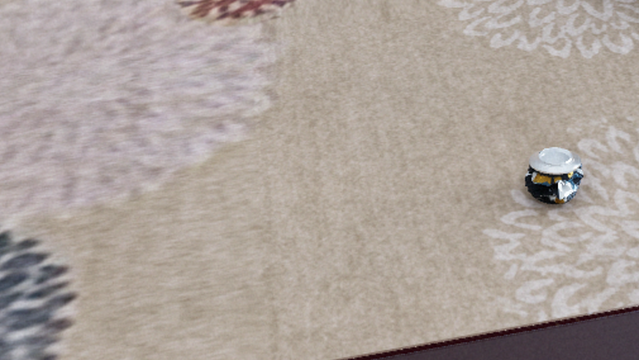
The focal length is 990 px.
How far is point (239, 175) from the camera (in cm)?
128.6
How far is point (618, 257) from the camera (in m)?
1.135
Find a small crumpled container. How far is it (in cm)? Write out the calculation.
Location: (556, 184)
Edges: (547, 203), (560, 148)
Size in pixels = sqrt((560 - 547)^2 + (203 - 148)^2) = 57 px
Actual size: about 6.9 cm
Depth = focal length * actual size / size in pixels = 990 * 6.9 / 57 = 119.8 cm
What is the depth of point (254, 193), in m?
1.259
